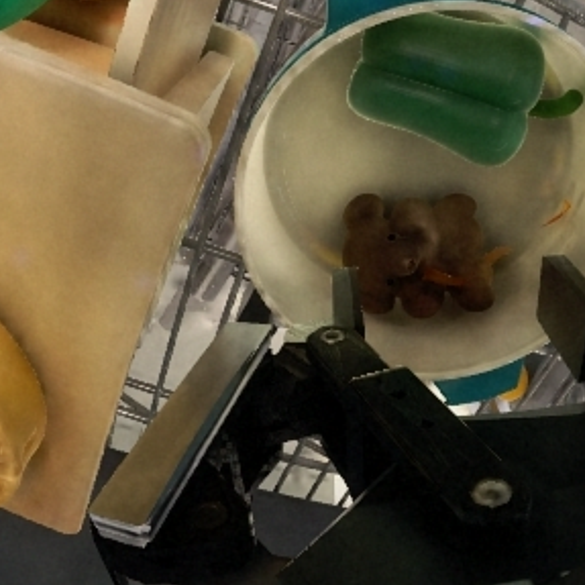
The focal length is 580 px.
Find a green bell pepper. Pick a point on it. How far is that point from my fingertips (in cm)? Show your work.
Where the fingertips would meet: at (448, 287), depth ≈ 17.1 cm
Green bell pepper: at (435, 68), depth ≈ 16.3 cm
Forward = object depth - fingertip depth = 16.3 - 17.1 = -0.8 cm
Right of the fingertips ≈ -0.5 cm
Down from the fingertips ≈ -6.4 cm
Straight-line distance = √(forward² + right² + down²) = √((-0.8)² + (-0.5)² + (-6.4)²) = 6.5 cm
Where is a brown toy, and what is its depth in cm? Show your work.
Location: (396, 261)
Opposite edges: (428, 203), (428, 317)
Size in the image = 317 - 203 = 114 px
True size ≈ 4.3 cm
Distance from the camera = focal length · true size / size in the image = 580 · 4.3 / 114 = 21.9 cm
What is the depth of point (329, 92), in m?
0.205
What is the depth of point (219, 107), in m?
0.200
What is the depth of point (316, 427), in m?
0.120
